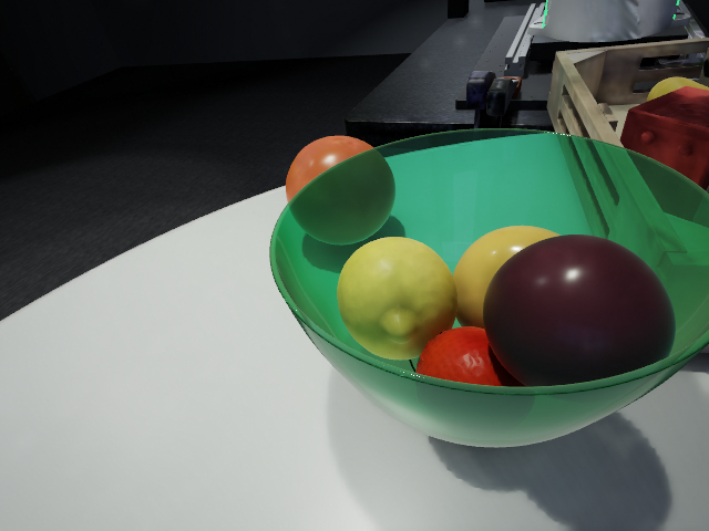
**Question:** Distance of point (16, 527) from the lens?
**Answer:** 16.9 centimeters

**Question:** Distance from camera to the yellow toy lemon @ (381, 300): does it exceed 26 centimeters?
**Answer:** No

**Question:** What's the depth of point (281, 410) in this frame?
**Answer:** 19.3 centimeters

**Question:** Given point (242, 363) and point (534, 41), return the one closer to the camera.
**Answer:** Point (242, 363)

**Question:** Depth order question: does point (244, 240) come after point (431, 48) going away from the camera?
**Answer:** No

